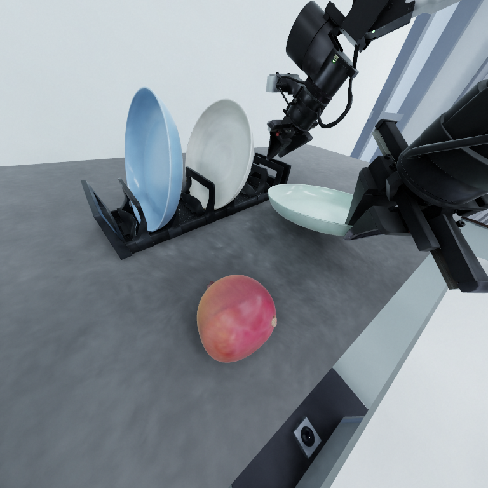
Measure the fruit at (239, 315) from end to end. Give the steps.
Physical size: about 6.8 cm
Opposite edges: (198, 328), (275, 305)
Size in pixels = sqrt((275 - 198)^2 + (328 - 305)^2) = 80 px
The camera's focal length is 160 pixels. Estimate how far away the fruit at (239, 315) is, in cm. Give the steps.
Distance = focal length * physical size / size in pixels = 160 * 6.8 / 80 = 13.6 cm
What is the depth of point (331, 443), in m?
0.49
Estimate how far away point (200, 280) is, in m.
0.23
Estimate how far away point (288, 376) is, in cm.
15.7
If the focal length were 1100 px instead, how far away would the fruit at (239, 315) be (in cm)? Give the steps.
Distance = focal length * physical size / size in pixels = 1100 * 6.8 / 80 = 93.5 cm
